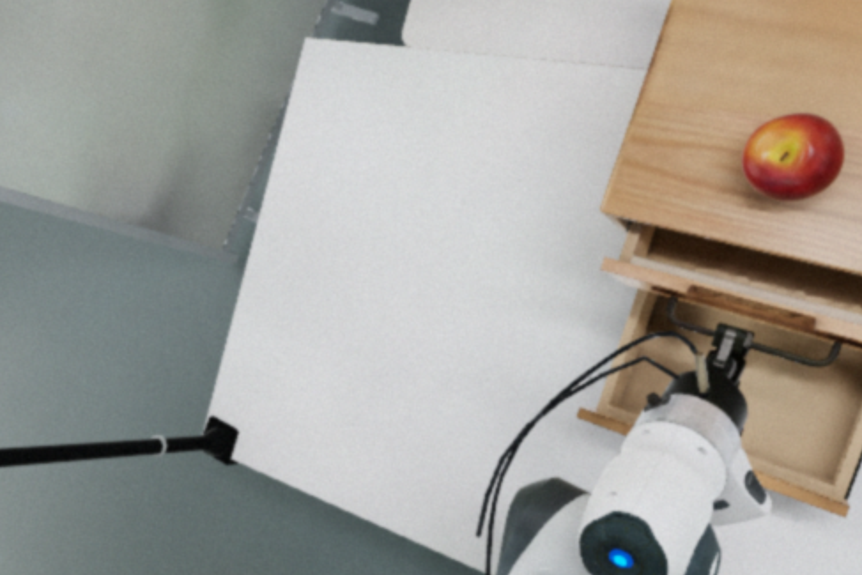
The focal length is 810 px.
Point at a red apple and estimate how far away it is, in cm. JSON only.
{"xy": [790, 154], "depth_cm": 74.2}
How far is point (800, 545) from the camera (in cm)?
104.7
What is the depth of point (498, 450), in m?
1.262
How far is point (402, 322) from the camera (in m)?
1.365
